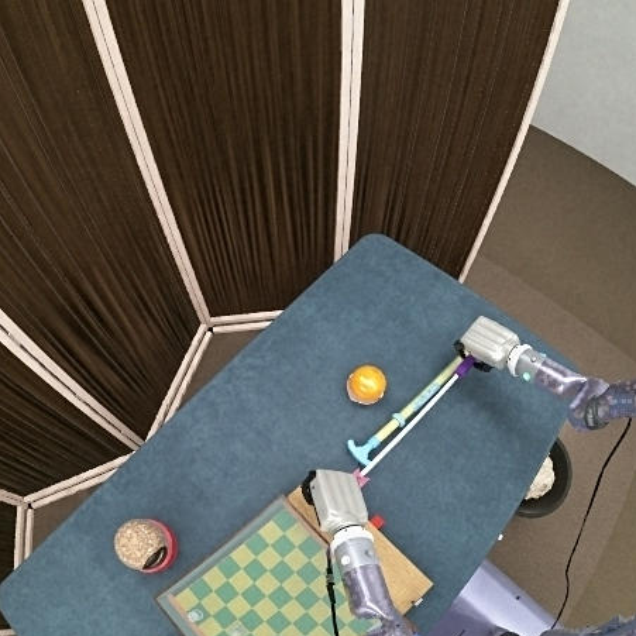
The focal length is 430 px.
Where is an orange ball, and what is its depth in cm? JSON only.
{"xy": [371, 389], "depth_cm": 85.8}
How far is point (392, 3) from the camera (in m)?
0.73
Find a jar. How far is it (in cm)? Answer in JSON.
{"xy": [138, 546], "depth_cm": 67.9}
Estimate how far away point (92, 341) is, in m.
1.07
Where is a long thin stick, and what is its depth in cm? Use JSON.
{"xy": [461, 370], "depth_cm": 83.7}
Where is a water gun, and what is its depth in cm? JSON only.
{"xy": [361, 457], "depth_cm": 82.4}
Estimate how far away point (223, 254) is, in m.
1.44
